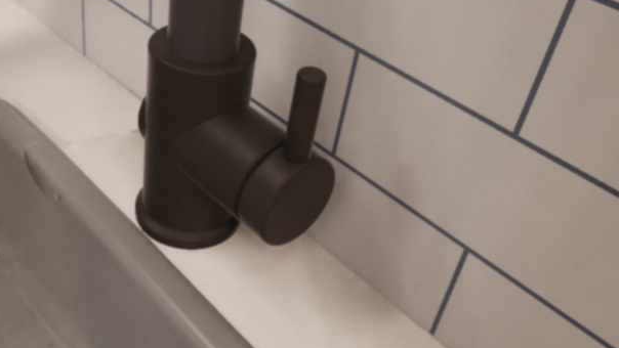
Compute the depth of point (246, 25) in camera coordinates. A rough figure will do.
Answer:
Point (246, 25) sits about 9 inches away.
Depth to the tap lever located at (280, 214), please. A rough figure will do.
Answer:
Looks like 8 inches.
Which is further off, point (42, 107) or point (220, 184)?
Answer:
That's point (42, 107).
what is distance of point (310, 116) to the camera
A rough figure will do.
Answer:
Somewhere near 7 inches.
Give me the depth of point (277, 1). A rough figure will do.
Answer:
About 8 inches.
